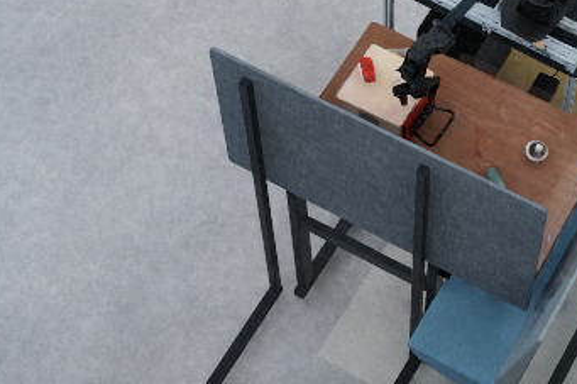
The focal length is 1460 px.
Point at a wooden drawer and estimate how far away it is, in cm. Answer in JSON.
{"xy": [413, 119], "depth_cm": 308.2}
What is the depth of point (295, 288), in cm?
368.1
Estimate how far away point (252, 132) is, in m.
3.015
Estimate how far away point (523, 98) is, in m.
3.198
